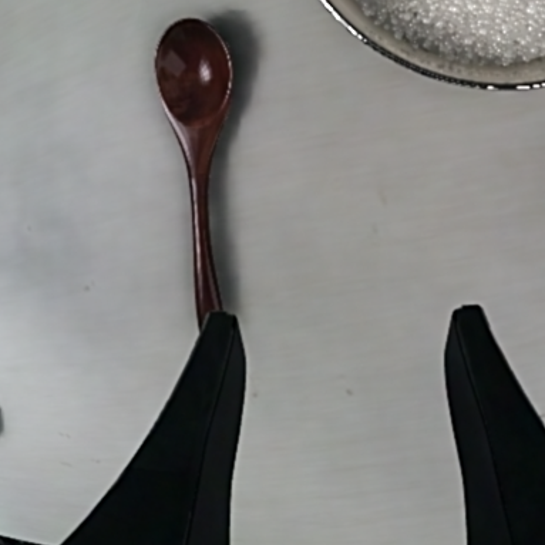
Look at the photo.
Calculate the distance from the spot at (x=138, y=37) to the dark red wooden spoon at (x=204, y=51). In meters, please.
0.040 metres.
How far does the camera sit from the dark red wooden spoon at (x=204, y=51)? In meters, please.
0.223 metres.
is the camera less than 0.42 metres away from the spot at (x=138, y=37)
Yep.
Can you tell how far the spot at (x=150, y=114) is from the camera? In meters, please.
0.248 metres.
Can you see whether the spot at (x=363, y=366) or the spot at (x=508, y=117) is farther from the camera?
The spot at (x=363, y=366).
